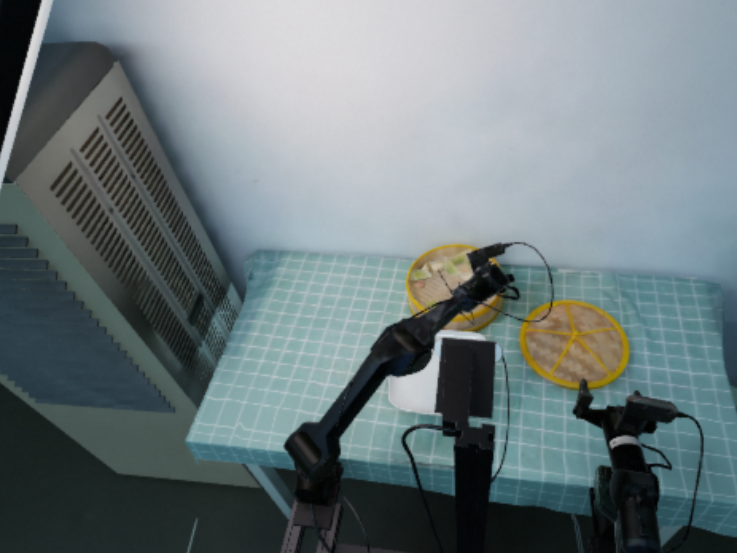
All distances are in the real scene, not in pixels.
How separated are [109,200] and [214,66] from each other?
377 millimetres

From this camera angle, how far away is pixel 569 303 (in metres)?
1.360

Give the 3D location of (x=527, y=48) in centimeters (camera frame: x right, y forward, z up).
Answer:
(31.6, 103.7, 45.0)

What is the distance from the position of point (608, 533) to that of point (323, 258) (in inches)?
39.89

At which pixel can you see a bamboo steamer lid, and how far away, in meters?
(596,335), 1.270 meters

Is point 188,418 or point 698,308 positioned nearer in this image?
point 698,308

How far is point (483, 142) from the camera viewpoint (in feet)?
4.001

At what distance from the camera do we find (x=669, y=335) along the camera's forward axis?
127.6cm

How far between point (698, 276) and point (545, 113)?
2.199ft

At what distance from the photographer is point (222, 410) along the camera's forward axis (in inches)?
51.73

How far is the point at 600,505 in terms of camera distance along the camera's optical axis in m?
0.917

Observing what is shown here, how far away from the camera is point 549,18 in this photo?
986mm

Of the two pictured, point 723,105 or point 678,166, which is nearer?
point 723,105

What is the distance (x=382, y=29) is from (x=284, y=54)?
0.228m

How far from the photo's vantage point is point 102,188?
1102 mm

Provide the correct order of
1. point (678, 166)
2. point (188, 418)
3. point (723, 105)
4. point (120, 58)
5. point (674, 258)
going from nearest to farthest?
point (723, 105)
point (678, 166)
point (120, 58)
point (674, 258)
point (188, 418)

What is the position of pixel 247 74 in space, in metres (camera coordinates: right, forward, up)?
(-0.269, 1.215, 0.454)

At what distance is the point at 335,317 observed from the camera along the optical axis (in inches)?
57.24
